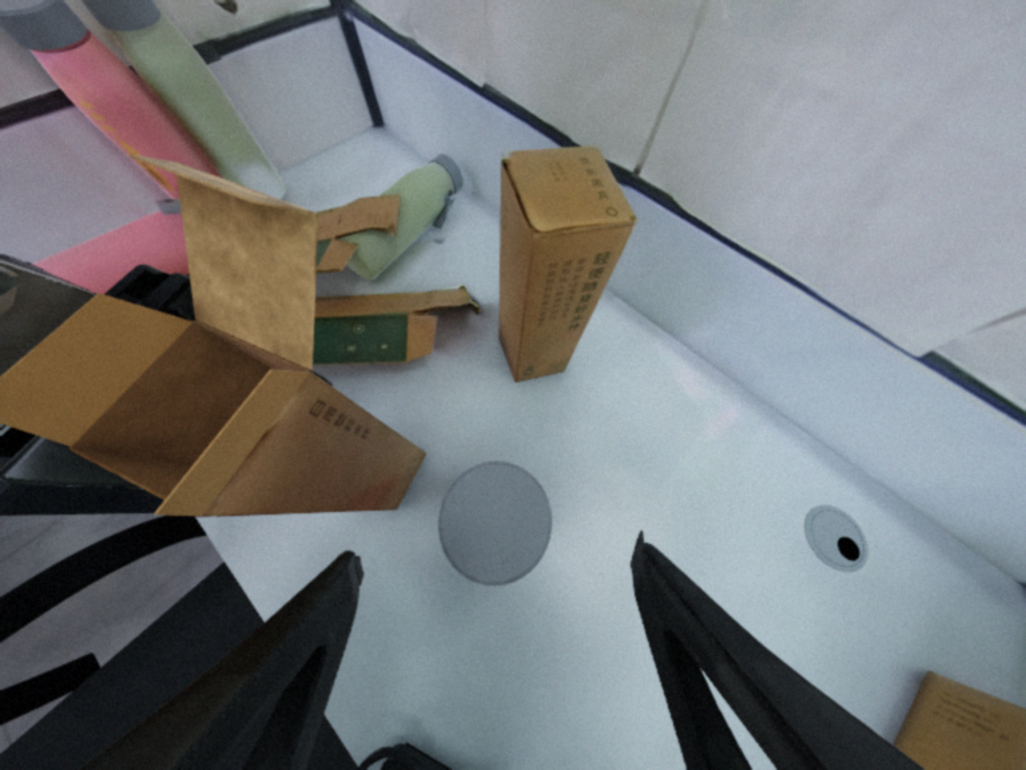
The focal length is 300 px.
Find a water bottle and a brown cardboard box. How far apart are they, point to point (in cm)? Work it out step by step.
Water bottle: at (492, 512), depth ≈ 11.7 cm
Brown cardboard box: at (253, 455), depth ≈ 11.2 cm
Gap across the image ≈ 9.1 cm
Depth gap = 11.7 − 11.2 = 0.5 cm
Total distance = √(gap across the image² + depth gap²) = √(9.1² + 0.5²) = 9.1 cm
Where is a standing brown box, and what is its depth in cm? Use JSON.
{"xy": [551, 229], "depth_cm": 16.1}
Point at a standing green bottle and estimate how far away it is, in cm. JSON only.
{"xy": [154, 63], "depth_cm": 28.7}
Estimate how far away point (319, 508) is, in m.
0.167
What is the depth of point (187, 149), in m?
0.334
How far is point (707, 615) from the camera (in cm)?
6.3
